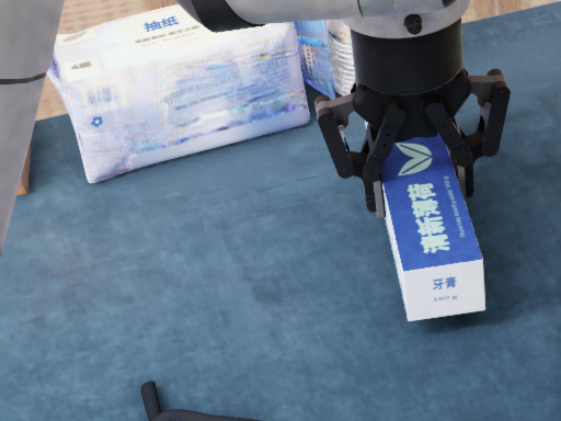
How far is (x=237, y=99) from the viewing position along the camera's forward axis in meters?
1.01

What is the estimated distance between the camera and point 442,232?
2.649 ft

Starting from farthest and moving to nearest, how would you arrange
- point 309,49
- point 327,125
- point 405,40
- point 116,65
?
point 309,49 > point 116,65 > point 327,125 > point 405,40

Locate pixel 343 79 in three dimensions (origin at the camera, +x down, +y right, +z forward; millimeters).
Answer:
(-119, 57, 1067)

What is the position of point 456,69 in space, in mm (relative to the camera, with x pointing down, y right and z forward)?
(-95, 118, 790)

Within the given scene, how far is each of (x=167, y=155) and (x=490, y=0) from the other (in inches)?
36.50

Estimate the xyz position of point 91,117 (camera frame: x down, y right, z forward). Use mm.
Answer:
(-78, -159, 989)

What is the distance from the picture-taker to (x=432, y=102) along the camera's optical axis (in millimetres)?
811

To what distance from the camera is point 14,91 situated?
0.696 feet

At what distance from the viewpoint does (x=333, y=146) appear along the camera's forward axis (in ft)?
2.74

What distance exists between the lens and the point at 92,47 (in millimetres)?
1008

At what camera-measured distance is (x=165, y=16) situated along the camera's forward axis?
3.396ft

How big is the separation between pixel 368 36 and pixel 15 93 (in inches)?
22.49

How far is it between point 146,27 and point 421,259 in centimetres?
36.9

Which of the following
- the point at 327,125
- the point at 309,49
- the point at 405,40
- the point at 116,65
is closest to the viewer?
the point at 405,40

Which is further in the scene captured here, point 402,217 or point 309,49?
point 309,49

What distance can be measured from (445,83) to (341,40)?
261 millimetres

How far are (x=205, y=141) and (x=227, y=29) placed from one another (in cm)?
36.5

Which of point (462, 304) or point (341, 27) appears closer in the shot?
point (462, 304)

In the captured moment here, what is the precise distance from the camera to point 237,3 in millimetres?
644

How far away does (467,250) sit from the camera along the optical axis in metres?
0.79

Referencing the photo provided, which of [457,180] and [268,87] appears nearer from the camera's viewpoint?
[457,180]

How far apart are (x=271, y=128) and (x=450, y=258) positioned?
30.2 centimetres
